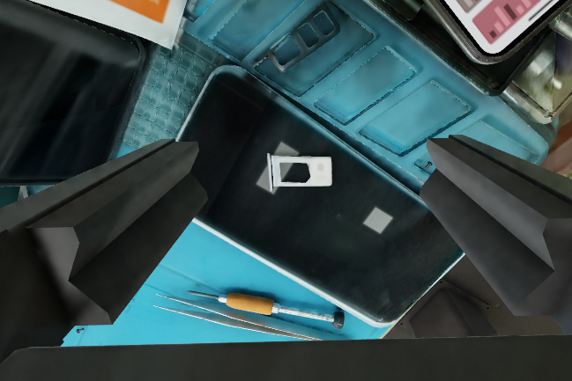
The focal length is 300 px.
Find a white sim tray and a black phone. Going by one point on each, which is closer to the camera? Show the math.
White sim tray: pixel (323, 162), depth ~ 14.6 cm
Black phone: pixel (346, 262), depth ~ 16.9 cm
Compare the depths: 14.6 < 16.9
Closer: white sim tray
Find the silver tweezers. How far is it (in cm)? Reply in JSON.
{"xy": [248, 320], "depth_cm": 18.7}
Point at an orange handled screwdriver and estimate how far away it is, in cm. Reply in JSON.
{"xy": [268, 304], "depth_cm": 18.3}
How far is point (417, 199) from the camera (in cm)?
15.5
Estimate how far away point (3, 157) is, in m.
0.116
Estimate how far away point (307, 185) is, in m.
0.150
